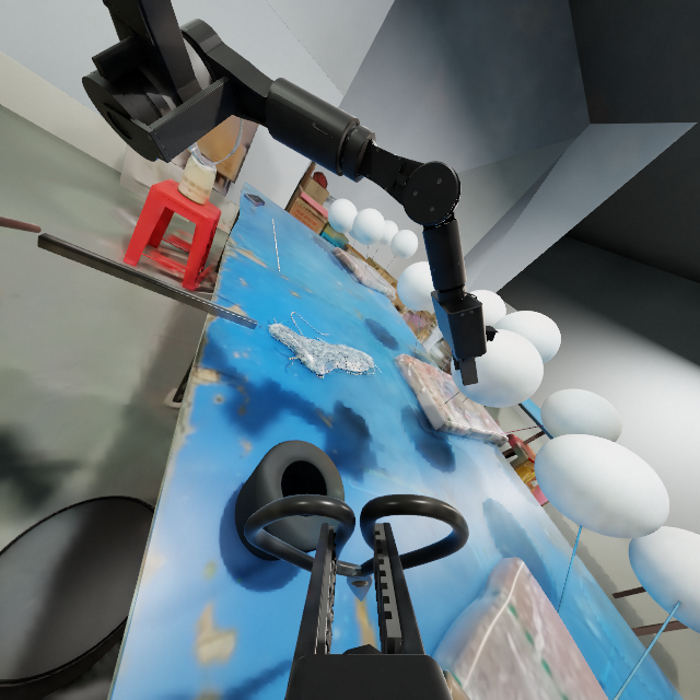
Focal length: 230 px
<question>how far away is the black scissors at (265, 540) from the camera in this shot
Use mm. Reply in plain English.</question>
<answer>Roughly 108 mm.</answer>
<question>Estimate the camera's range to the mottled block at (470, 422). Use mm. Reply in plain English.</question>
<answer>I'd estimate 886 mm.</answer>
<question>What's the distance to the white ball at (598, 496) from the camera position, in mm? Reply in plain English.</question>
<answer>Close to 439 mm.</answer>
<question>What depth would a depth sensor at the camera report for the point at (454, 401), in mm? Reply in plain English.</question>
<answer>Maybe 937 mm.</answer>
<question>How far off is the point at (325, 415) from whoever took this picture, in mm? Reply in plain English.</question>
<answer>497 mm from the camera.</answer>
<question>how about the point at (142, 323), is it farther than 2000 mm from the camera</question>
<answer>nope</answer>
